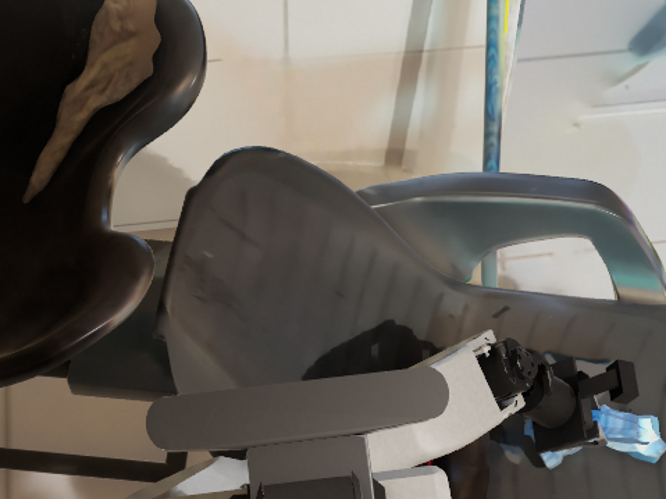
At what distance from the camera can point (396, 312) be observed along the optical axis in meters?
1.76

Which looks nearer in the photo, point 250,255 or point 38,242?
point 38,242

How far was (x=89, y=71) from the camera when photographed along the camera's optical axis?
152.9 cm

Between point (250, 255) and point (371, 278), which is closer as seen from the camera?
point (250, 255)

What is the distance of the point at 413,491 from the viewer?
878mm

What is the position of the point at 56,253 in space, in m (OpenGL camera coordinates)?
(-0.279, -0.004, -1.419)

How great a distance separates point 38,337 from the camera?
130.6 centimetres

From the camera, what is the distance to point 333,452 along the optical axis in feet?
2.65

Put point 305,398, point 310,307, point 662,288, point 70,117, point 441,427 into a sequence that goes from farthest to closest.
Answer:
point 662,288, point 310,307, point 70,117, point 441,427, point 305,398

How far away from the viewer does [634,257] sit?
1788 mm

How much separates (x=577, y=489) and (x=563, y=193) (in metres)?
0.37

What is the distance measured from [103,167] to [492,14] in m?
0.58

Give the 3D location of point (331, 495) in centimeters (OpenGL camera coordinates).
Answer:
(-0.1, -14.0, -79.9)

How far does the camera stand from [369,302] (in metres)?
1.73

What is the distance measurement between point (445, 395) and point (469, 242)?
101.3cm

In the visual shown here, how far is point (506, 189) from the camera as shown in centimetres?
176.1

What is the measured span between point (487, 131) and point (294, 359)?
1.567 ft
